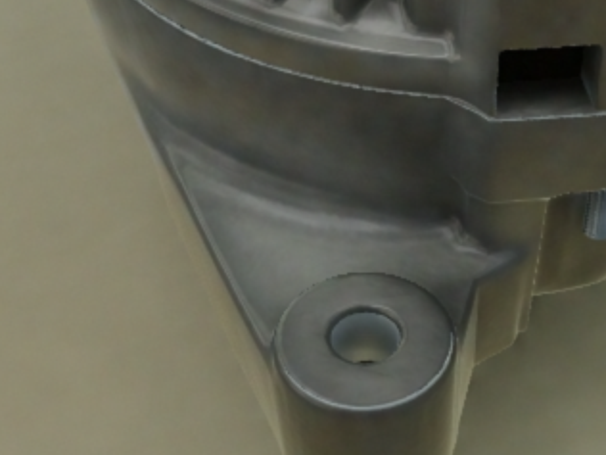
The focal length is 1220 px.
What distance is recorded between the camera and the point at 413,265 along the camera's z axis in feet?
0.58

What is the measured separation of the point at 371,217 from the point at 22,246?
0.11 m

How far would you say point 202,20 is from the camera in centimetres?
16.9

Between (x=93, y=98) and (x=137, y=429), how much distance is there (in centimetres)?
9.7

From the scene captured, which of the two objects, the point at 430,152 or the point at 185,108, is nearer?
the point at 430,152

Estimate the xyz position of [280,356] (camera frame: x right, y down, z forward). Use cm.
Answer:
(-0.3, 1.7, 16.2)

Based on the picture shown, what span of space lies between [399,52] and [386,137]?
1.6cm

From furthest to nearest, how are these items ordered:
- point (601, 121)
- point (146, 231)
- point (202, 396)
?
point (146, 231), point (202, 396), point (601, 121)

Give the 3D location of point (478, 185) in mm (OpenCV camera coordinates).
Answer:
(24, -6, 166)

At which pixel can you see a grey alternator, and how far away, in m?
[392, 191], 0.178 m

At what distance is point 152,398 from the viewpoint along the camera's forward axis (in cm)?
23.5

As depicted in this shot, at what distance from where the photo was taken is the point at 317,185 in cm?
18.2

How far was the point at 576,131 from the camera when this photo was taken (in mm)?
158

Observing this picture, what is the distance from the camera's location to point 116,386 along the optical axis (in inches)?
9.33

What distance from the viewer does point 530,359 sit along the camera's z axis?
23.5 centimetres

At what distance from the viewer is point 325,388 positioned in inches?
6.19

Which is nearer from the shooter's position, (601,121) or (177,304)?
(601,121)

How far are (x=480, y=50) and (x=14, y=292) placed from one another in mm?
137
